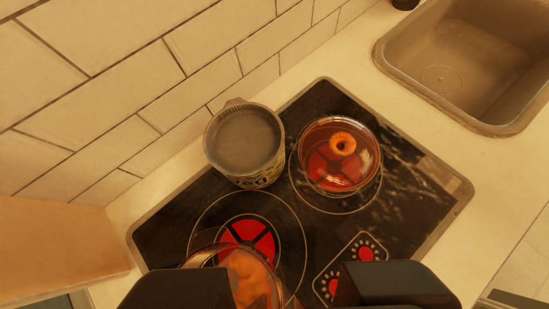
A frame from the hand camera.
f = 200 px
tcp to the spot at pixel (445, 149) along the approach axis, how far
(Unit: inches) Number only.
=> 3.4
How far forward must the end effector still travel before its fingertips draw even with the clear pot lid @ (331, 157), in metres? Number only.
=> 0.071
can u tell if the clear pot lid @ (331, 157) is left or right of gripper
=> right
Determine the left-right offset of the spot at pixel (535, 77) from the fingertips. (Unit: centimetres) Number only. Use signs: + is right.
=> 32.7
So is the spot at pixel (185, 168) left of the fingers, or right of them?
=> left
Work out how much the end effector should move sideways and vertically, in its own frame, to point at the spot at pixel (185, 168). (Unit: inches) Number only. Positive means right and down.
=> -3.9, -2.4
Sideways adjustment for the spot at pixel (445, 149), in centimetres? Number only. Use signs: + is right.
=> 17.1
